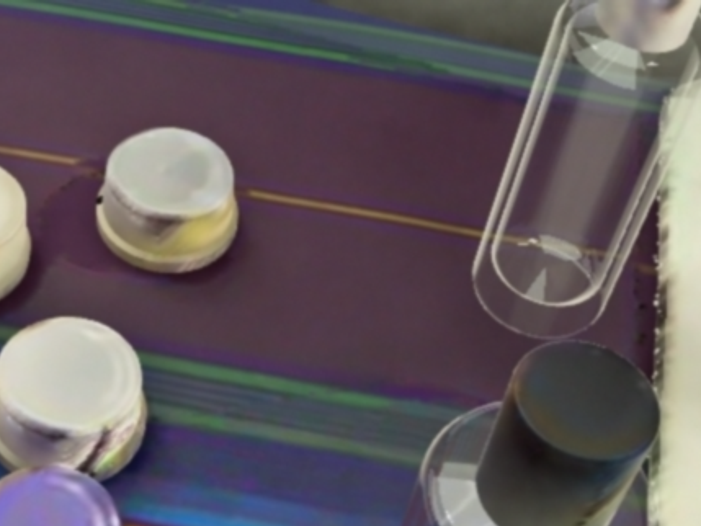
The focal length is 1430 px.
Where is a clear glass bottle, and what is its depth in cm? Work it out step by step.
Pixel: (595, 214)
Edge pixels: (514, 141), (658, 188)
Apparent span = √((658 − 514)² + (188 − 141)²) = 151 px
Actual span ≈ 3.1 cm
Distance = focal length × actual span / apparent span = 1430 × 3.1 / 151 = 29.4 cm
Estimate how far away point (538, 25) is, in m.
0.50
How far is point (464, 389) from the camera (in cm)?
31.7
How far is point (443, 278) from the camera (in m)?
0.34
